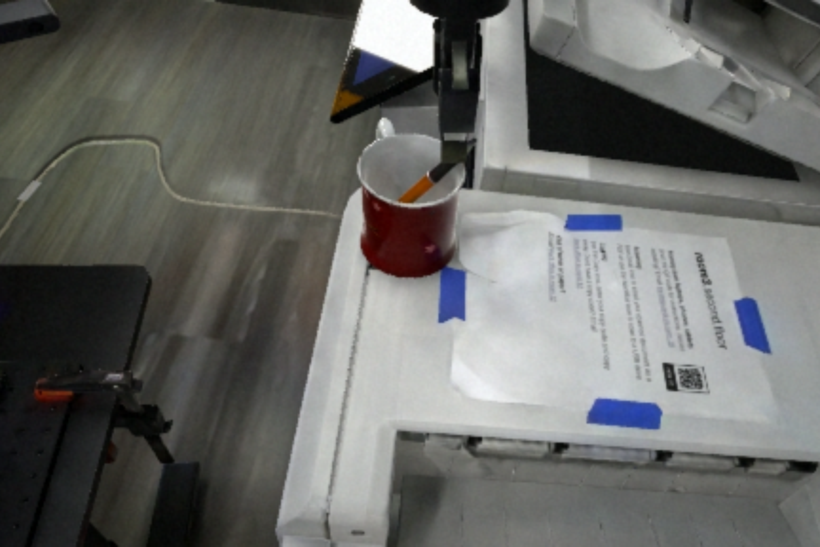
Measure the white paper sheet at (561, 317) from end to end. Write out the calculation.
Actual span ≈ 30.3 cm
Endpoints: (438, 310), (764, 329)
Span in pixels = √((764 − 438)² + (329 − 310)²) = 327 px
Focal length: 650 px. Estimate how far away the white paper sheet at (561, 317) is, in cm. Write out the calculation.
Distance = focal length × actual span ÷ span in pixels = 650 × 30.3 ÷ 327 = 60.2 cm
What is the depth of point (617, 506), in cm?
57.7
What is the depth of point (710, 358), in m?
0.578
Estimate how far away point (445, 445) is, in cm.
52.8
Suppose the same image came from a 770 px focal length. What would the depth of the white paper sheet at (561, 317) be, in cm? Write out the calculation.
Distance = focal length × actual span ÷ span in pixels = 770 × 30.3 ÷ 327 = 71.3 cm
